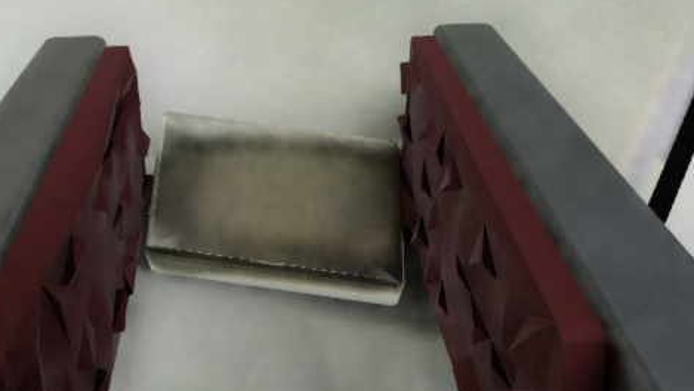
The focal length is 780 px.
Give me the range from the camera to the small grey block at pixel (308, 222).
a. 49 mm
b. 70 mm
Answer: b.
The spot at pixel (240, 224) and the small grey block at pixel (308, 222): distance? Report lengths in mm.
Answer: 6 mm
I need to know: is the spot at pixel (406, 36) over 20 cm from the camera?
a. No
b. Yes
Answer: a.
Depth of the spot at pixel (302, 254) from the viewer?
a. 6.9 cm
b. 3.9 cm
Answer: a.
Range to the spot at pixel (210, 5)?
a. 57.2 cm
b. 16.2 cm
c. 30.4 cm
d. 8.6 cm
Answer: d.
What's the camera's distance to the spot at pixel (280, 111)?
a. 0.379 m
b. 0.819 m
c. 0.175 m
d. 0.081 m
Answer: d.
